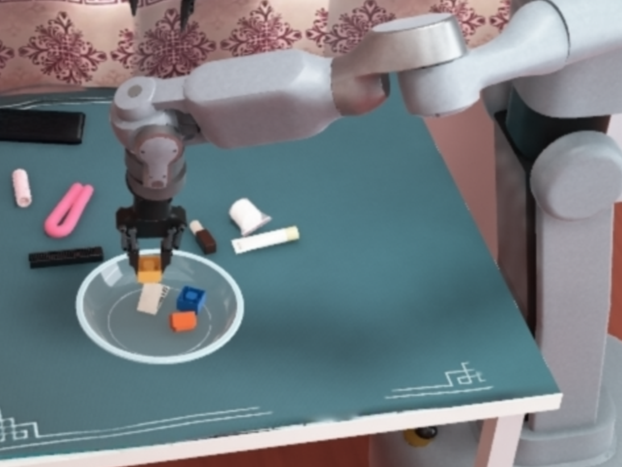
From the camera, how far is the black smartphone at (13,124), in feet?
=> 8.3
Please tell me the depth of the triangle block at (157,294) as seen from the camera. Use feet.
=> 7.4
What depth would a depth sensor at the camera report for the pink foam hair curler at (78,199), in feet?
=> 7.9
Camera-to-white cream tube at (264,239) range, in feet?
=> 7.8
